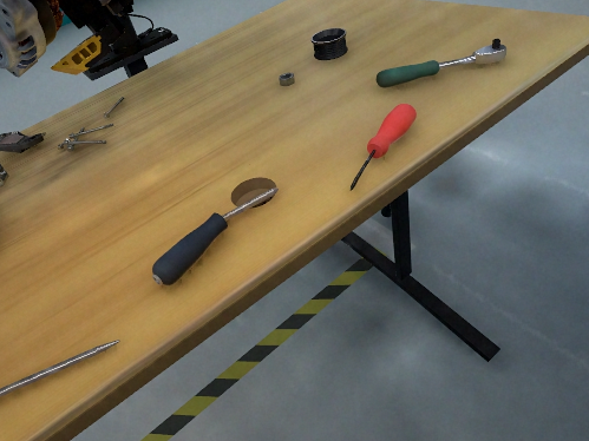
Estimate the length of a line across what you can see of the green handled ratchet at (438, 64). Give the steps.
Real span ~ 16.0 cm
Opposite edges: (376, 80), (506, 47)
Apparent span = sqrt((506 - 376)**2 + (80 - 47)**2) = 134 px
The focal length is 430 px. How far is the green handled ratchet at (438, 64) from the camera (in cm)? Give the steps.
Distance = focal length * real span / apparent span = 430 * 16.0 / 134 = 51.3 cm
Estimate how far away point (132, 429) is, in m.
1.073
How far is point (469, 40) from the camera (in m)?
0.605
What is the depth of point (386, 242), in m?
1.318
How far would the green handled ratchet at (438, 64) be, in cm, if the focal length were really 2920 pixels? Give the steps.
Distance = focal length * real span / apparent span = 2920 * 16.0 / 134 = 348.7 cm
